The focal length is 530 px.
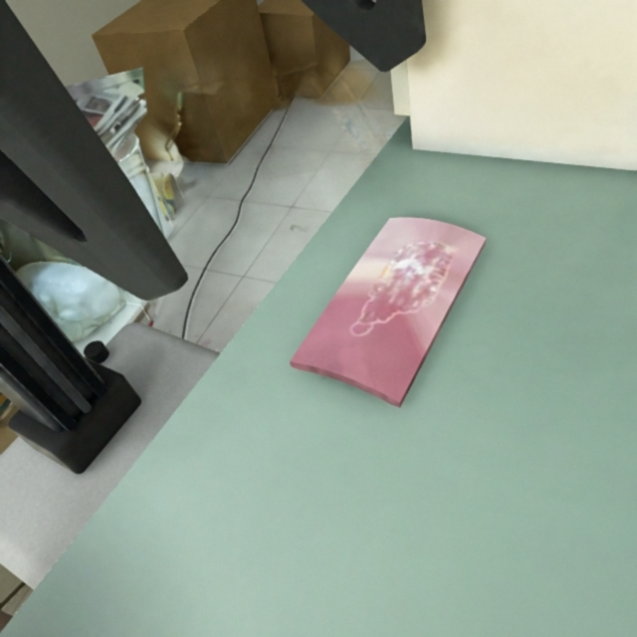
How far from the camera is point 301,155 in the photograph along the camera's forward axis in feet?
5.813

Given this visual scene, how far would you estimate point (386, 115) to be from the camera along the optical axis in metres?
1.853

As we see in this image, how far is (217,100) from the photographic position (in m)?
1.697

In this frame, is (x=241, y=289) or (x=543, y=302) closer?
(x=543, y=302)

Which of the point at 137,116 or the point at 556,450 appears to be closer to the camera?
the point at 556,450

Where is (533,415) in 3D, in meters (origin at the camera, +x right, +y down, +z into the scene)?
(0.050, 0.022, 0.122)

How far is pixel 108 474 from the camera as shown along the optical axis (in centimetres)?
85.3

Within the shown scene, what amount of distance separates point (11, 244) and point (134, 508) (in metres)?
1.303

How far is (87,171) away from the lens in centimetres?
6.9

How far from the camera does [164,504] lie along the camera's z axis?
0.122m

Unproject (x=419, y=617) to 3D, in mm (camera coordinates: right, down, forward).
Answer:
(19, 56, 98)

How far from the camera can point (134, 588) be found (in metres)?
0.110

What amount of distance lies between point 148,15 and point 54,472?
1.430m

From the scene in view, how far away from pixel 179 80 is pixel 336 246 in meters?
1.674

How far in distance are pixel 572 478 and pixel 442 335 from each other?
0.047 m

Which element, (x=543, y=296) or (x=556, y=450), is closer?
(x=556, y=450)

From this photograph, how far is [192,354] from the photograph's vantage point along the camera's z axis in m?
0.995
